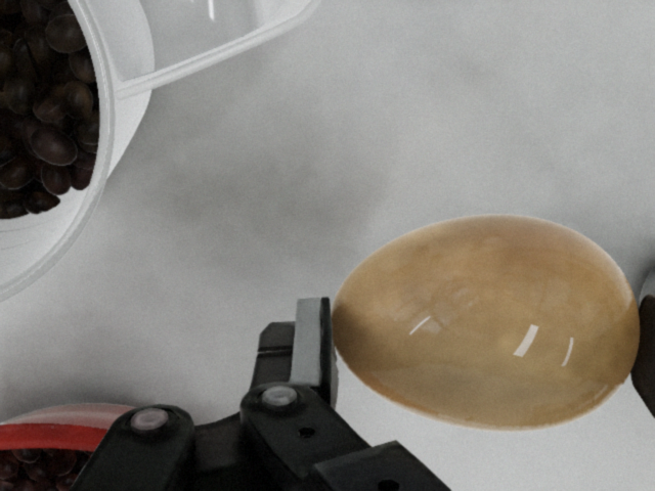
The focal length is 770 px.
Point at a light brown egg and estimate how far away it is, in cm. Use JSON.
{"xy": [457, 311], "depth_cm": 13.9}
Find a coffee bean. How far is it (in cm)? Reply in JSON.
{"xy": [57, 147], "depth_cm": 16.8}
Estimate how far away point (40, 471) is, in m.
0.237
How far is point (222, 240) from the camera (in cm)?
23.1
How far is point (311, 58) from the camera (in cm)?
21.3
